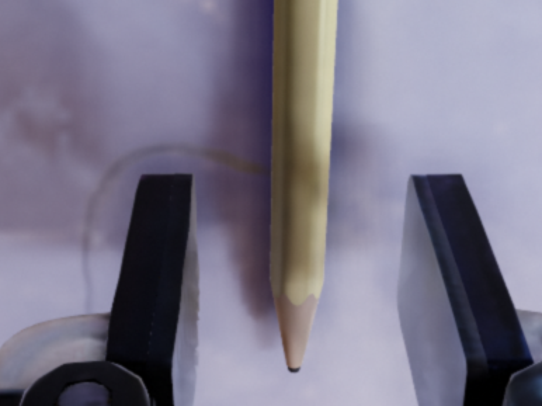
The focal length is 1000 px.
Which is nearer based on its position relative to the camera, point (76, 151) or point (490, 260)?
point (490, 260)

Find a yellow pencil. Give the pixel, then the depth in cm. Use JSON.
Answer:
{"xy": [298, 214], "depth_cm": 13.2}

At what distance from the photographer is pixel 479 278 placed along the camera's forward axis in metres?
0.11

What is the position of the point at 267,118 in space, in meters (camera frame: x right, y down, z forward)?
(0.000, -0.011, 0.132)

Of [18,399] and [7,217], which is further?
[7,217]

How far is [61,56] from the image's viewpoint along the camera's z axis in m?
0.13

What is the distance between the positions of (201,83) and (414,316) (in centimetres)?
4.0

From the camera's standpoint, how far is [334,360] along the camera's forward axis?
0.16 m

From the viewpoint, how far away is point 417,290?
0.398ft

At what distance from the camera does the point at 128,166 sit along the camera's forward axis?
5.35 inches

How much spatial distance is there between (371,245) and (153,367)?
5.5 cm

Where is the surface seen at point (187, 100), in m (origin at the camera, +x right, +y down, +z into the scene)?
(-0.011, -0.013, 0.130)

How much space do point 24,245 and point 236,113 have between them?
37mm

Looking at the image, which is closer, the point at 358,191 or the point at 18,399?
the point at 18,399

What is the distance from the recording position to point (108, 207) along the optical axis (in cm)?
14.0

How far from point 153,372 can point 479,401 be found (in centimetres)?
3.2

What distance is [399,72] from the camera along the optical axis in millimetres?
128

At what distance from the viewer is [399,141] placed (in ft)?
0.44
